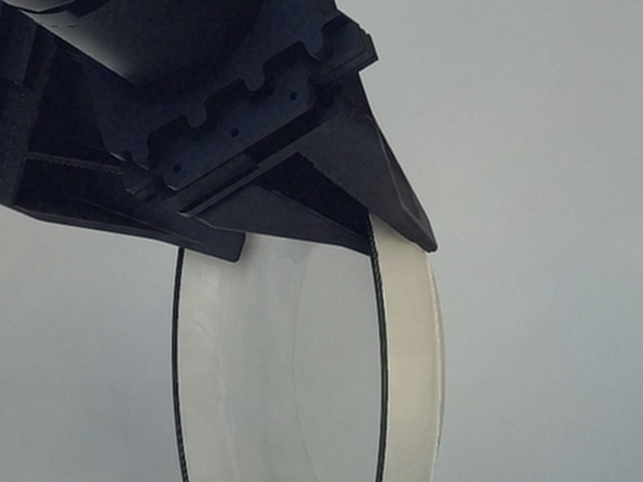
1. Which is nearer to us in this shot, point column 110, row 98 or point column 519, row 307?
Point column 110, row 98.
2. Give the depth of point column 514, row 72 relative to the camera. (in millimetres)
1448 millimeters.
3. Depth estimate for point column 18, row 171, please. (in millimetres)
1060 millimeters.
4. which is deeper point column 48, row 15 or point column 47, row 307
Point column 47, row 307.
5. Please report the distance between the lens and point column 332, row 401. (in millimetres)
1030 millimeters.
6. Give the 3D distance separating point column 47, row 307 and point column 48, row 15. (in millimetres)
445 millimeters.
